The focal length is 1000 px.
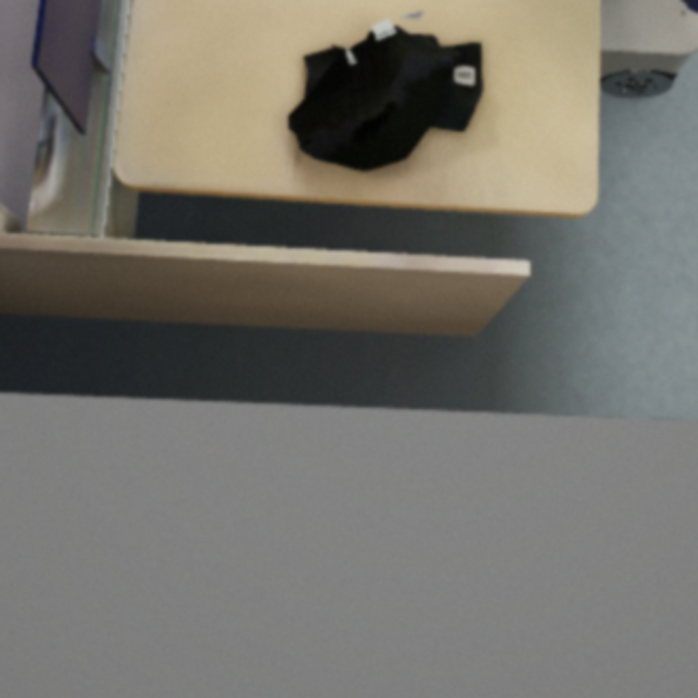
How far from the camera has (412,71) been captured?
1755mm

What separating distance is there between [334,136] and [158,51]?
0.383 metres

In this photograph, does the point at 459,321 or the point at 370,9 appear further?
the point at 459,321

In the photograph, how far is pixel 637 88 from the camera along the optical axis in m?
2.501

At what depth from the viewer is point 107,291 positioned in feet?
6.961

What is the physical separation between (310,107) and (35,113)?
1.737 feet

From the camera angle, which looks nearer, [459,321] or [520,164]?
[520,164]

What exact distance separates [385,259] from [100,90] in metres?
0.590

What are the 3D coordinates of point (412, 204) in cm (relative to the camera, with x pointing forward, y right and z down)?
(182.1, 11.7, -26.7)

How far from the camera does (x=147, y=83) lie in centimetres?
184.7

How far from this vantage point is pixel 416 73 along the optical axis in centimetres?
176.0

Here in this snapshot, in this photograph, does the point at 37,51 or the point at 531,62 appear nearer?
the point at 37,51

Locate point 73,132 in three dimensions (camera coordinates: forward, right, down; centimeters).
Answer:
(177.1, -47.8, -38.1)

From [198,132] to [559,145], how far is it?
0.667 meters

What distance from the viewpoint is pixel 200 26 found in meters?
1.859

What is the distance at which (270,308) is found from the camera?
2.239m

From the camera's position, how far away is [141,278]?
1947 millimetres
